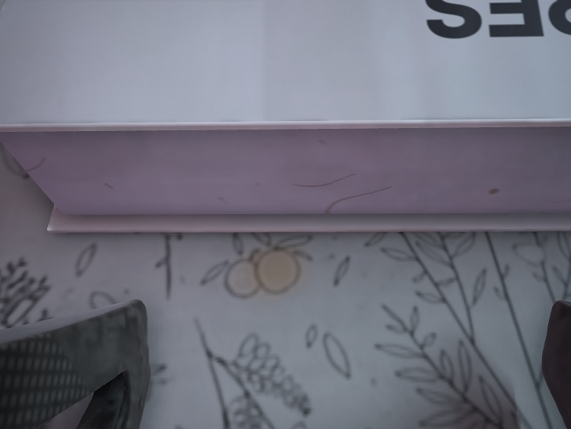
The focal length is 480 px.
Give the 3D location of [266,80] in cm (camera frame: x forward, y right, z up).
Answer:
(8.2, -0.3, 2.3)

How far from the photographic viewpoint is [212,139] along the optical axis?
0.086 metres

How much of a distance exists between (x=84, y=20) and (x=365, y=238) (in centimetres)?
7.2

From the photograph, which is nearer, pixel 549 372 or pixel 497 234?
pixel 549 372

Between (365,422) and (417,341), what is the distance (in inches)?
0.74

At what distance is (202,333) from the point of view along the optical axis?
0.324 ft

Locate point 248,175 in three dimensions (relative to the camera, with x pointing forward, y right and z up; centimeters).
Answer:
(9.6, -0.7, 0.8)

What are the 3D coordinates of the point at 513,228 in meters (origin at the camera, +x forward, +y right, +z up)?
(0.106, 0.050, -0.003)

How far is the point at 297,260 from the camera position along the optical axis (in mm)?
106

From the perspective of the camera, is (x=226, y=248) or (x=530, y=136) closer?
(x=530, y=136)

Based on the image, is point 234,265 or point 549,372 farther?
point 234,265

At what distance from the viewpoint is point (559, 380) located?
0.260 ft

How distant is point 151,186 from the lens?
0.327 ft

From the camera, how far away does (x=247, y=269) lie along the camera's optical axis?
0.105 metres

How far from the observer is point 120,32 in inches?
3.50

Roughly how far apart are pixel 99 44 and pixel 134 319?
4.9 centimetres

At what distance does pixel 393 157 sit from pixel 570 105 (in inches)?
1.15

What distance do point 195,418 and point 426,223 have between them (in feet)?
0.205

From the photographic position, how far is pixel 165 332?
0.099 metres

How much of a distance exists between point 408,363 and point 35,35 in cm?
9.4

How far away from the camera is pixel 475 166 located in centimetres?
9.2
